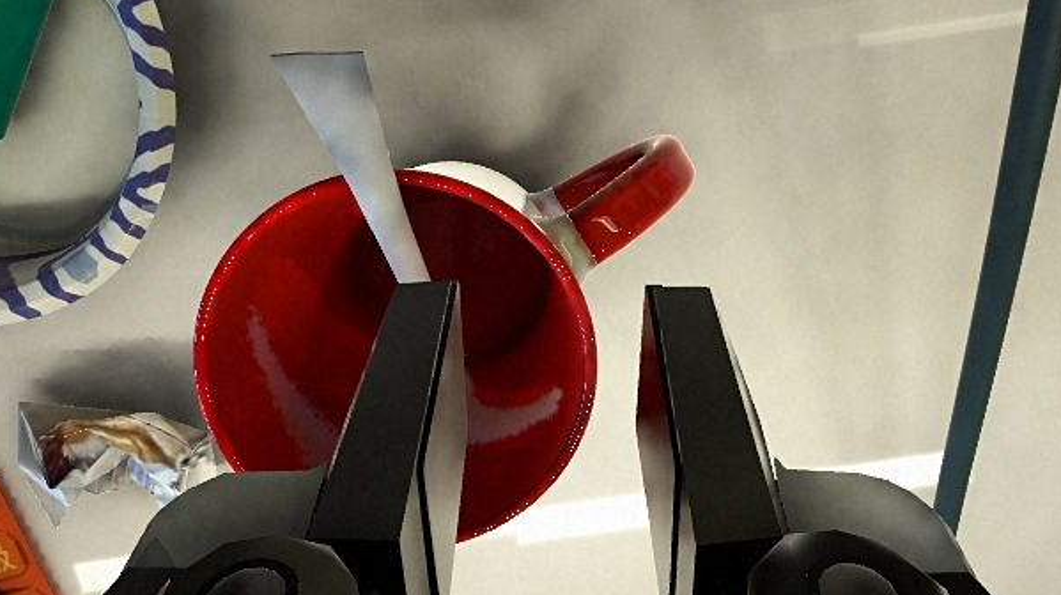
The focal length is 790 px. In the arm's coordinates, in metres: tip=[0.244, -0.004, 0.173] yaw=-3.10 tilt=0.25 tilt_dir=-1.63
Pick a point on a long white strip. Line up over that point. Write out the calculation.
Long white strip: pixel (321, 80)
Going straight down, the gripper lands at: (547, 224)
Gap right in the picture ≈ -0.036 m
Gap up in the picture ≈ 0.031 m
Picture right, in the arm's axes = (cos(yaw), sin(yaw)) = (cos(-3.10), sin(-3.10)) = (-0.999, -0.042)
Picture up, in the arm's axes = (-sin(yaw), cos(yaw)) = (0.042, -0.999)
Move = gap right × picture right + gap up × picture up = -0.036 × (-0.999, -0.042) + 0.031 × (0.042, -0.999) = (0.037, -0.029) m
Target = tip + move = (0.244, -0.004) + (0.037, -0.029) = (0.281, -0.033) m
Distance to move = √(0.037² + (-0.029)²) = 0.047 m
Lined up to begin with (within 0.02 m)? 0.047 ≥ 0.02, so no
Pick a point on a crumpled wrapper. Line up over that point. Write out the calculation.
Crumpled wrapper: pixel (59, 441)
Going straight down, the gripper lands at: (547, 224)
Gap right in the picture ≈ -0.163 m
Gap up in the picture ≈ -0.085 m
Picture right, in the arm's axes = (cos(yaw), sin(yaw)) = (cos(-3.10), sin(-3.10)) = (-0.999, -0.042)
Picture up, in the arm's axes = (-sin(yaw), cos(yaw)) = (0.042, -0.999)
Move = gap right × picture right + gap up × picture up = -0.163 × (-0.999, -0.042) + (-0.085) × (0.042, -0.999) = (0.159, 0.092) m
Target = tip + move = (0.244, -0.004) + (0.159, 0.092) = (0.403, 0.088) m
Distance to move = √(0.159² + 0.092²) = 0.184 m
Lined up to begin with (within 0.02 m)? 0.184 ≥ 0.02, so no
